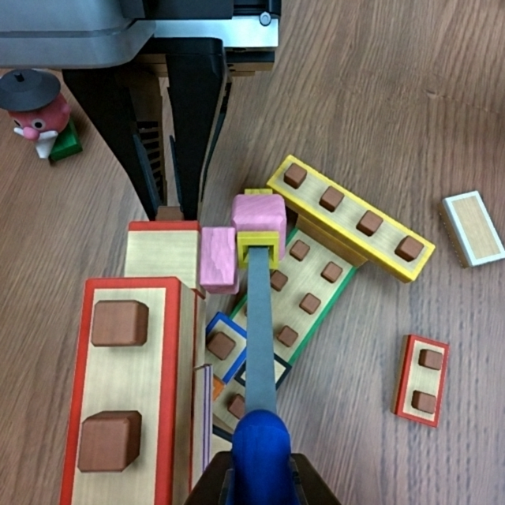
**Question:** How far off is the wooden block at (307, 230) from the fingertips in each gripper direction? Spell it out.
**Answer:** four centimetres right, three centimetres up, twenty-one centimetres forward

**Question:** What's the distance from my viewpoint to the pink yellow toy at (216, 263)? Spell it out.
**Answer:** fifteen centimetres

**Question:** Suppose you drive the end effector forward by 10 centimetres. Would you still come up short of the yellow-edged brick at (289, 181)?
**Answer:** yep

